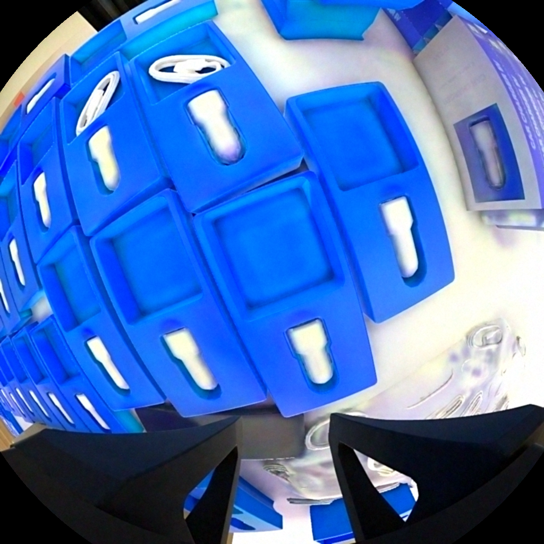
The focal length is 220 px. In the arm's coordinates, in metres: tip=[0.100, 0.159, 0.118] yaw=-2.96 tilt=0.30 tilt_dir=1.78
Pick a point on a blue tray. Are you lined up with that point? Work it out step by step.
Blue tray: at (260, 275)
Going straight down, the gripper lands at: (280, 353)
Gap right in the image: about -0.014 m
Gap up in the image: about 0.047 m
Image right, in the arm's axes = (cos(yaw), sin(yaw)) = (cos(-2.96), sin(-2.96)) = (-0.984, -0.181)
Image up, in the arm's axes = (-sin(yaw), cos(yaw)) = (0.181, -0.984)
Move = gap right * image right + gap up * image up = -0.014 * (-0.984, -0.181) + 0.047 * (0.181, -0.984) = (0.022, -0.044) m
Target = tip + move = (0.100, 0.159) + (0.022, -0.044) = (0.122, 0.115) m
Distance to move = sqrt(0.022^2 + (-0.044)^2) = 0.049 m
Lined up (within 0.02 m)? 0.049 >= 0.02, so no
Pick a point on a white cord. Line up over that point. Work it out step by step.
White cord: at (92, 105)
Going straight down, the gripper lands at: (280, 353)
Gap right in the image: about -0.170 m
Gap up in the image: about 0.205 m
Image right, in the arm's axes = (cos(yaw), sin(yaw)) = (cos(-2.96), sin(-2.96)) = (-0.984, -0.181)
Image up, in the arm's axes = (-sin(yaw), cos(yaw)) = (0.181, -0.984)
Move = gap right * image right + gap up * image up = -0.170 * (-0.984, -0.181) + 0.205 * (0.181, -0.984) = (0.204, -0.171) m
Target = tip + move = (0.100, 0.159) + (0.204, -0.171) = (0.304, -0.012) m
Distance to move = sqrt(0.204^2 + (-0.171)^2) = 0.266 m
Lined up to begin with (within 0.02 m)? 0.266 >= 0.02, so no
